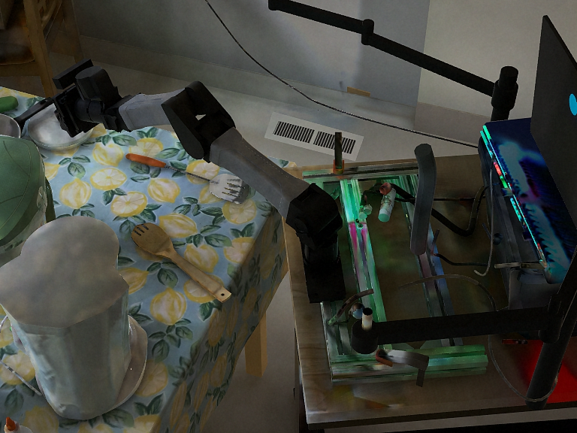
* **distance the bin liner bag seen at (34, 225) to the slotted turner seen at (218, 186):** 0.45 meters
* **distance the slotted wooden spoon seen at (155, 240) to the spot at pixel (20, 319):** 0.54 meters
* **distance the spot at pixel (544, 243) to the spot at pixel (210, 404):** 0.79 meters
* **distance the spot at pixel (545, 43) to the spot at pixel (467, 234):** 0.45 meters
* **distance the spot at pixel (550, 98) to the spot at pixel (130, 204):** 0.92 meters
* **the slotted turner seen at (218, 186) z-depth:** 2.09 meters
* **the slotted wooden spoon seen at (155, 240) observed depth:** 1.97 meters
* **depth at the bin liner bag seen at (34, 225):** 1.78 meters
